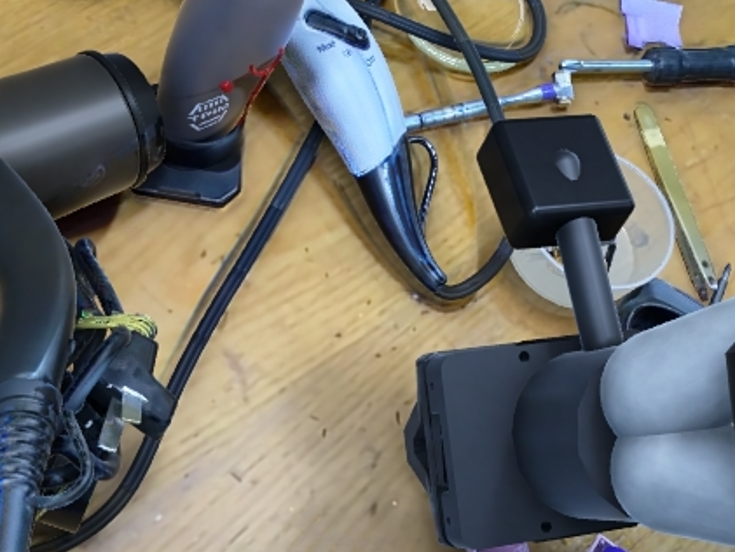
Compute the depth of the hair clipper seen at column 206, row 41 in camera coordinates. Roughly is fine.
Roughly 63 cm.
Kindly provide the distance between the hair clipper seen at column 206, row 41 and the spot at pixel column 297, row 287. Roughly is fine.
Roughly 12 cm.
What's the camera's distance to the spot at pixel column 460, row 413? Roughly is fine.
Roughly 56 cm.
Work out how much farther the spot at pixel column 355, row 105 lies from the camera than the spot at pixel column 6, row 259 does. Roughly is fine.
Roughly 14 cm.
Which one's further back, the spot at pixel column 355, row 196 or the spot at pixel column 126, row 551?
The spot at pixel column 355, row 196.
Camera distance of the spot at pixel column 297, row 287? Roughly is fine.
Roughly 70 cm.
Depth of the spot at pixel column 397, row 320 from the viewer? Roughly is fine.
Roughly 71 cm.
